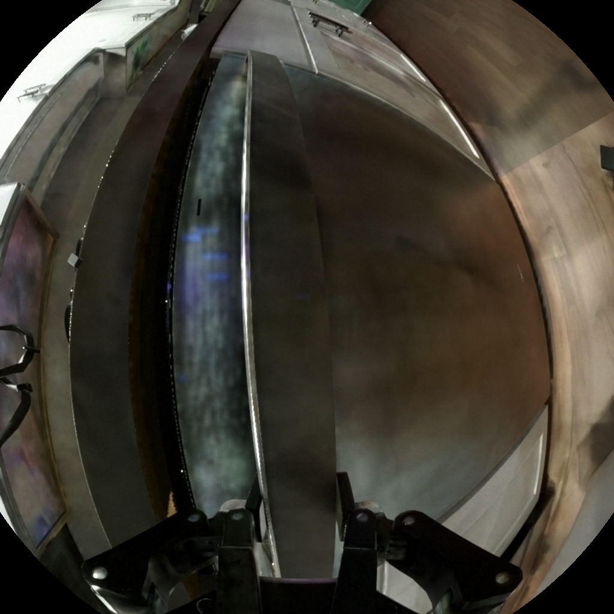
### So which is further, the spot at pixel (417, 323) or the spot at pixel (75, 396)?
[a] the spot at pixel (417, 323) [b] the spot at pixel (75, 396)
a

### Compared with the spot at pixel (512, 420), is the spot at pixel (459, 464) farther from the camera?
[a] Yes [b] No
b

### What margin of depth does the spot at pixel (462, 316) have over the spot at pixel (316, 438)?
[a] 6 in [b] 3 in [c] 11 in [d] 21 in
a

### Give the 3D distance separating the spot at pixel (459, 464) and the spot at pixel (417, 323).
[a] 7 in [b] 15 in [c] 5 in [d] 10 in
a

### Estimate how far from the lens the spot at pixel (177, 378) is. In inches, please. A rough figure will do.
5 in.

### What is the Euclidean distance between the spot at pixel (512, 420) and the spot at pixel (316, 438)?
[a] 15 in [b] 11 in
a

